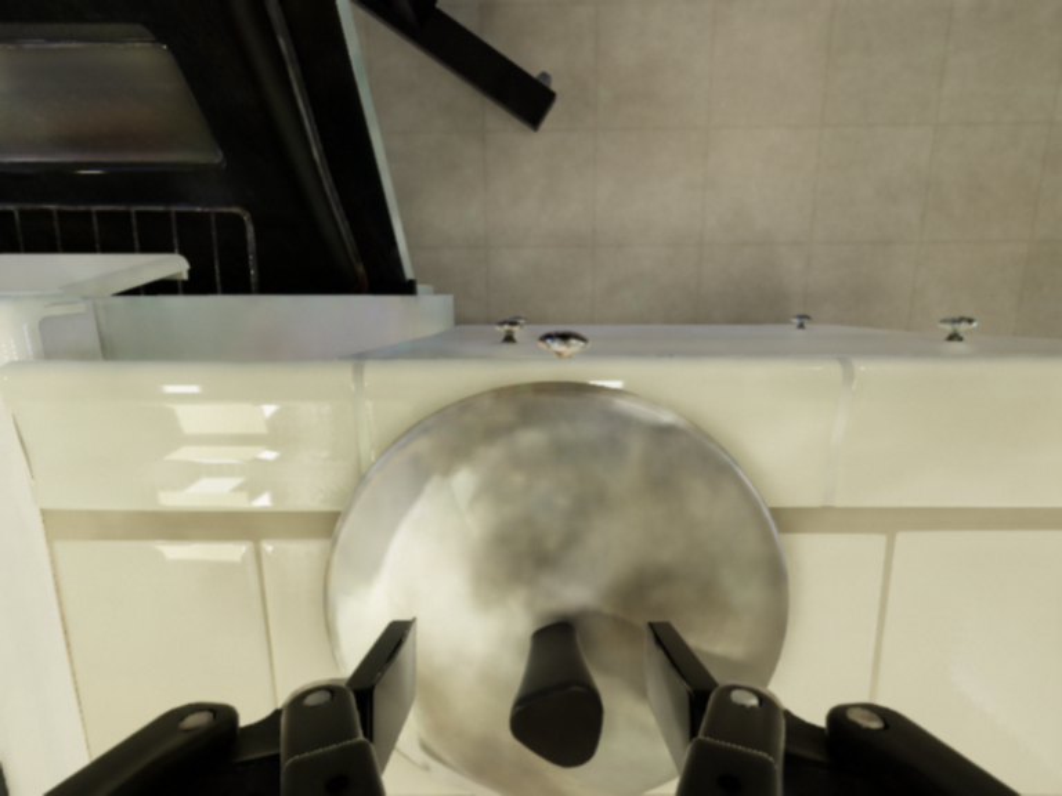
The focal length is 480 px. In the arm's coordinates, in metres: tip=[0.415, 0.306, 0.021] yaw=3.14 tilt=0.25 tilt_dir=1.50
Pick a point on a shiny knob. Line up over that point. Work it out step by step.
Shiny knob: at (549, 342)
Where the gripper would land: (530, 619)
Offset right in the picture: about 0.009 m
Offset up in the picture: about 0.076 m
Picture right, in the arm's axes = (cos(yaw), sin(yaw)) = (cos(3.14), sin(3.14)) = (-1.000, 0.002)
Picture up, in the arm's axes = (-sin(yaw), cos(yaw)) = (-0.002, -1.000)
Move = offset right * picture right + offset up * picture up = 0.009 * (-1.000, 0.002) + 0.076 * (-0.002, -1.000) = (-0.009, -0.076) m
Target = tip + move = (0.415, 0.306) + (-0.009, -0.076) = (0.406, 0.230) m
Length of the move = sqrt((-0.009)^2 + (-0.076)^2) = 0.077 m
Already lined up (within 0.02 m)? 0.077 >= 0.02, so no
